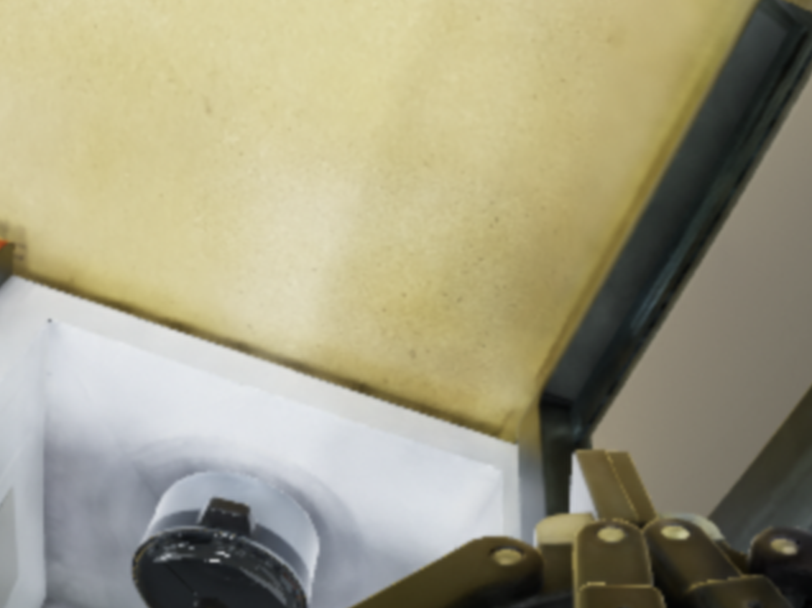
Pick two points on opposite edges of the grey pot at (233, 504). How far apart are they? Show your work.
Actual span ≈ 11.4 cm
Opposite edges: (163, 496), (316, 559)
Span in the image = √((316 − 163)² + (559 − 496)²) = 165 px
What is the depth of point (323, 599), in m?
0.595
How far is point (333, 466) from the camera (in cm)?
50.2
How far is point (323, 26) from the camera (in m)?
0.379
